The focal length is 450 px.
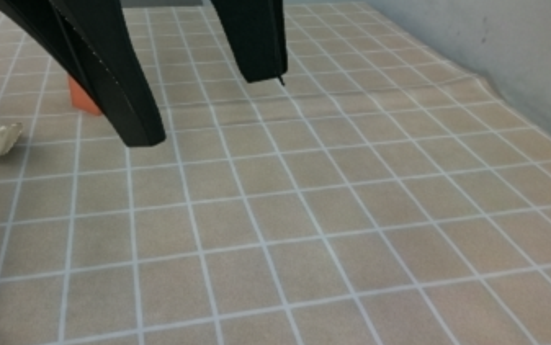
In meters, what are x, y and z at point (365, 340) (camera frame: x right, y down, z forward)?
(0.044, 0.085, 0.234)

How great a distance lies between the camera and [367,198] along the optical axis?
0.328m

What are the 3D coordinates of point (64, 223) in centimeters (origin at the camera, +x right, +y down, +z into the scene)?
(-13.7, 3.3, 27.8)

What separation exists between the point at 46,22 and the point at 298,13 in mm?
557

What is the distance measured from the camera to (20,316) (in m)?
0.220

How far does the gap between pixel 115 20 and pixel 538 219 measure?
0.306m

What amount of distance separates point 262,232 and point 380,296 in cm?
7.9

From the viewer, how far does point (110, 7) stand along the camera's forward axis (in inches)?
5.00

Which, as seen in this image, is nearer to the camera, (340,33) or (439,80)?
(439,80)

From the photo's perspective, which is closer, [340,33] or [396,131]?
[396,131]

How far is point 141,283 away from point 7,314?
7.1 centimetres

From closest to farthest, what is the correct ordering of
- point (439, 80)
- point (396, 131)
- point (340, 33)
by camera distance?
point (396, 131)
point (439, 80)
point (340, 33)

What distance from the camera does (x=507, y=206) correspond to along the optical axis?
13.20 inches

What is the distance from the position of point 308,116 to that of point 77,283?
25.0cm

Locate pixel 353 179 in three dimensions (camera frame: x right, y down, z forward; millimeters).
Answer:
(56, 5, 345)

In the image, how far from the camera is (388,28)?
628mm

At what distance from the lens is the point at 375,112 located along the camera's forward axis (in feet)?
1.420

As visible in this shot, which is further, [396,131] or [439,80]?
[439,80]

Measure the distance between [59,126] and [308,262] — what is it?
243 millimetres

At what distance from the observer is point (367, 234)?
0.978 feet

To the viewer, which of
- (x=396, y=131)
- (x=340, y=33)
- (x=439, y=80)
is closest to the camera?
(x=396, y=131)

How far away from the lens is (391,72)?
510 millimetres

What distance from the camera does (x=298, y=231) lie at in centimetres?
29.4
